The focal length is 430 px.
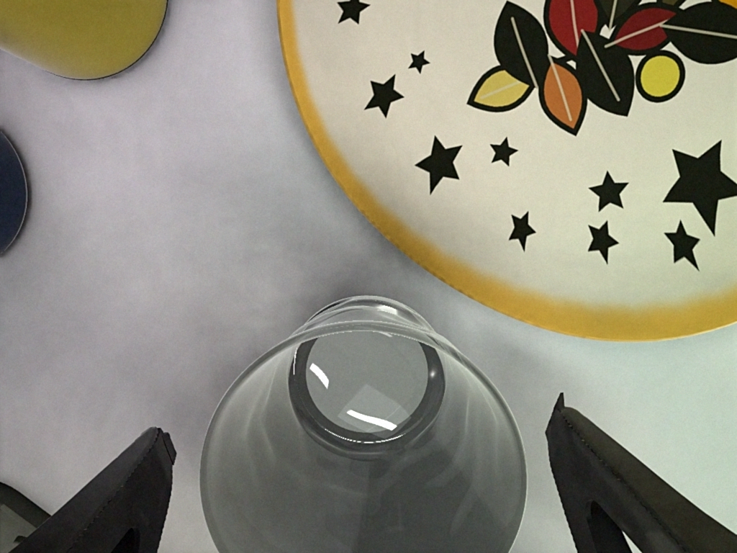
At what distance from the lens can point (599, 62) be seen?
0.497 feet

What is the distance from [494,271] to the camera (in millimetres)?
146

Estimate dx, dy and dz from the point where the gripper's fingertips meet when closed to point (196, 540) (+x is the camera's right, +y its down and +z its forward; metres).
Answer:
(-0.071, 0.073, 0.076)

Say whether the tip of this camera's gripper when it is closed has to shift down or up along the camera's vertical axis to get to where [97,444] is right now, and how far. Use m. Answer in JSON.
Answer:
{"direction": "down", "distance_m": 0.031}

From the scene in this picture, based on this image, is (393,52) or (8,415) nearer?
(393,52)

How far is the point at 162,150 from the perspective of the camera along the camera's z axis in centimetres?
16.1

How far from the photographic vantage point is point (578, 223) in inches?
6.14

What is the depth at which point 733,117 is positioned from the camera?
15.3 centimetres

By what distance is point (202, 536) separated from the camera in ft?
0.588

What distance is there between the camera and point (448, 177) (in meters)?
0.153

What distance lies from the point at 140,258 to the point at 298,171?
7.0cm

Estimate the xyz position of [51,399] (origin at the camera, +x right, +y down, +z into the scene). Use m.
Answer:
(-0.129, 0.050, 0.173)

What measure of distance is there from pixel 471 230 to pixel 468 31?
0.070 metres

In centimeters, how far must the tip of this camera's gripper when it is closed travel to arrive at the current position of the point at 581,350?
10.8

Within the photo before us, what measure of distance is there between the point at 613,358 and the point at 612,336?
0.037m

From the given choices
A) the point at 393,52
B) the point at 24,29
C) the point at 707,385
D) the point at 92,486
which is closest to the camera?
the point at 92,486

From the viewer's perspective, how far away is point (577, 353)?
16.9 centimetres

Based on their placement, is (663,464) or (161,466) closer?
(161,466)

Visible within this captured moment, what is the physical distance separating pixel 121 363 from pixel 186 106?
104 mm

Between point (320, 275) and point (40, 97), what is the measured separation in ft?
0.406

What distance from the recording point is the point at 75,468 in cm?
17.6

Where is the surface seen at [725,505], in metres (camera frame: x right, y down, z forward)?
(0.147, 0.094, 0.176)

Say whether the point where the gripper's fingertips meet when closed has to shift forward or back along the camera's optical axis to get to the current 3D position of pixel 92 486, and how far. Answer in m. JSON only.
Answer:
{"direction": "back", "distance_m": 0.024}

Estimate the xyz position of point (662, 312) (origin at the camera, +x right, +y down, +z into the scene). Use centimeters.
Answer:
(9.9, 1.2, 14.4)

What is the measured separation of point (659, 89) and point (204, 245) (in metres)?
0.177

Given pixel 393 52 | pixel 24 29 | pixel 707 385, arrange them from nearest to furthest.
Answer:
pixel 24 29 → pixel 393 52 → pixel 707 385

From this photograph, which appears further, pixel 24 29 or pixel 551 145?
pixel 551 145
